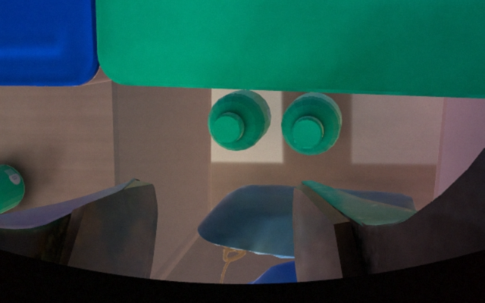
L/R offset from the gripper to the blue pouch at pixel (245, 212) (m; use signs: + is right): 0.006
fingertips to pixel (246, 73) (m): 0.036
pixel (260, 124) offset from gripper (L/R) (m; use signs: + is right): 0.013
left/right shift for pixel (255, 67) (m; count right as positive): 0.009
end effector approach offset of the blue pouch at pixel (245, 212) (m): 0.053
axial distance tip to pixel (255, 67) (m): 0.036
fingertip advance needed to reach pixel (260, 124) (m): 0.094
